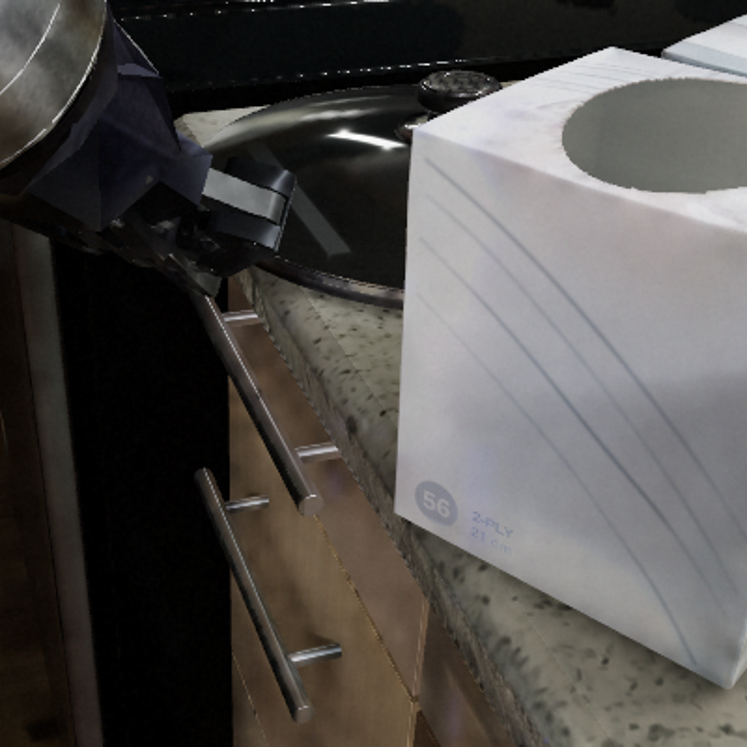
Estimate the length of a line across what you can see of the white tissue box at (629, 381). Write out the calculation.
Physical span ~ 16.0 cm
Endpoints: (577, 608), (703, 69)
Apparent span = sqrt((703 - 577)**2 + (608 - 69)**2) = 554 px
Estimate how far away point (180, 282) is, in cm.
46.5
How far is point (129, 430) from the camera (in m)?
0.782
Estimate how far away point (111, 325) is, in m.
0.736
